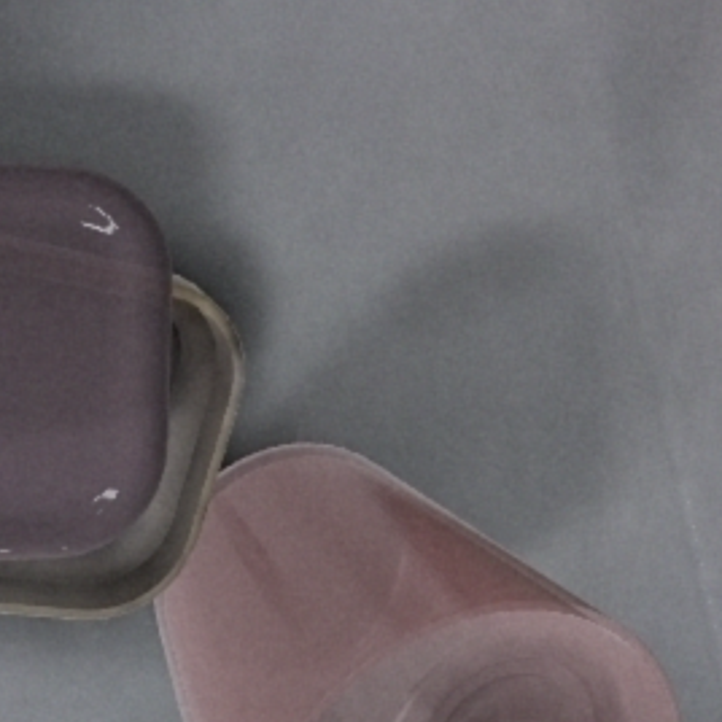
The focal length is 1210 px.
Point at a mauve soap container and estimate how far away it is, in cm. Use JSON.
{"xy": [28, 416], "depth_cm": 20.1}
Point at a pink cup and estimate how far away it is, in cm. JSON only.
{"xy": [418, 682], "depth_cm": 26.8}
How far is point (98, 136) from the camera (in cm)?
23.4
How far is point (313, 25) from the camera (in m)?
0.244
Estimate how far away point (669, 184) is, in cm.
26.8
